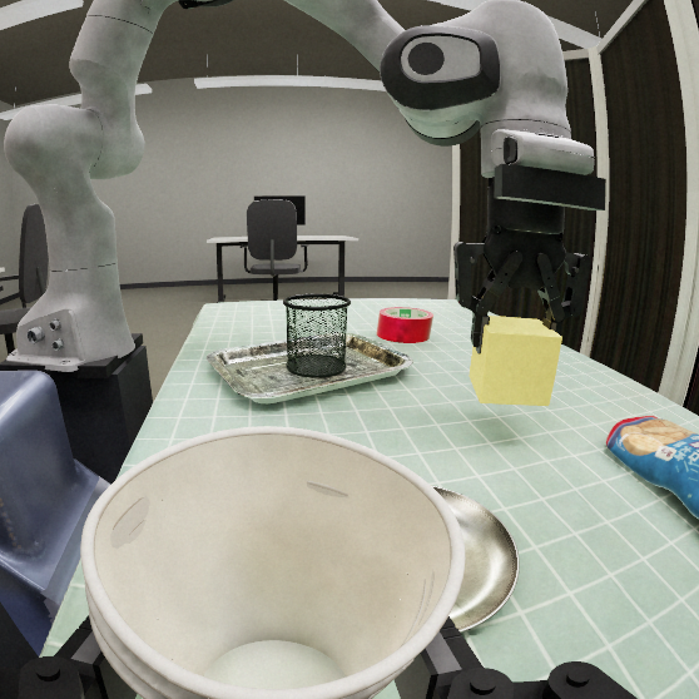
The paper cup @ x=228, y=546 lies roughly 2.6 centimeters from the fingertips.
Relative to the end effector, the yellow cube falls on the right.
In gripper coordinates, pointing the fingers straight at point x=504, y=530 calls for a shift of 15.0 centimeters right and 4.3 centimeters down.
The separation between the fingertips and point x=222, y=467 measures 4.7 centimeters.
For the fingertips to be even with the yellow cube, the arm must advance 23.2 centimeters.
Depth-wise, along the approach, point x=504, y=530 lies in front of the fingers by 14.2 centimeters.
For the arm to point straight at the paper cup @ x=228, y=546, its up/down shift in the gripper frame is 2.0 centimeters up.
